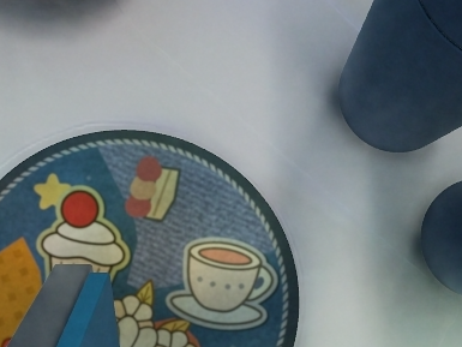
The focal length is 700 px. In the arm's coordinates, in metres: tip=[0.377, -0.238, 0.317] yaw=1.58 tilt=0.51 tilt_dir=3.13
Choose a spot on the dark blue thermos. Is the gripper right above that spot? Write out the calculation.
Dark blue thermos: pixel (402, 81)
Where the gripper would land: (294, 259)
Offset right in the image ~ 0.032 m
Offset up in the image ~ 0.066 m
Image right, in the arm's axes = (cos(yaw), sin(yaw)) = (cos(1.58), sin(1.58)) = (-0.009, 1.000)
Image up, in the arm's axes = (-sin(yaw), cos(yaw)) = (-1.000, -0.009)
Move = offset right * image right + offset up * image up = 0.032 * (-0.009, 1.000) + 0.066 * (-1.000, -0.009) = (-0.066, 0.031) m
Goal = tip + move = (0.377, -0.238) + (-0.066, 0.031) = (0.311, -0.207) m
Distance to move = sqrt((-0.066)**2 + 0.031**2) = 0.073 m
Lined up (within 0.02 m)? 0.073 >= 0.02, so no
